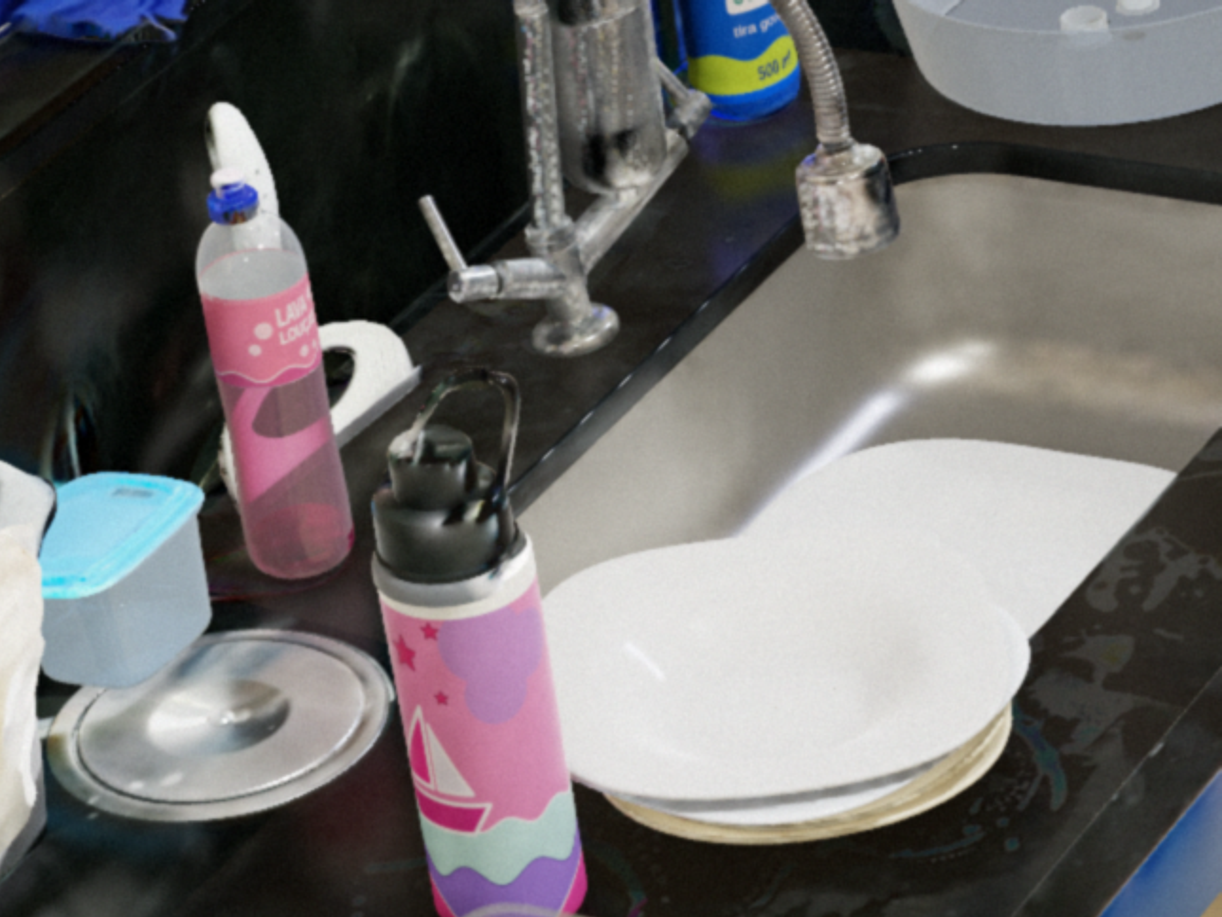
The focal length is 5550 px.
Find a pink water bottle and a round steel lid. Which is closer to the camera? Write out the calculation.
Pink water bottle: pixel (508, 717), depth ≈ 250.2 cm
Round steel lid: pixel (213, 717), depth ≈ 276.5 cm
Compare the depths: 250.2 < 276.5
Answer: pink water bottle
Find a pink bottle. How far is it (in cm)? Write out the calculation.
Location: (252, 332)
Edges: (216, 381), (323, 362)
Span in pixels = √((323 − 216)² + (381 − 362)²) = 109 px
Actual span ≈ 5.6 cm
Distance from the camera = focal length × actual span ÷ span in pixels = 5550 × 5.6 ÷ 109 = 285.1 cm
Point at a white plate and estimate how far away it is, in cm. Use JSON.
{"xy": [664, 669], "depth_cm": 267.3}
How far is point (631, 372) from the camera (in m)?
3.00
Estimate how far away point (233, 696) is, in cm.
278.5
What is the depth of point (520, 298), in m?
3.01
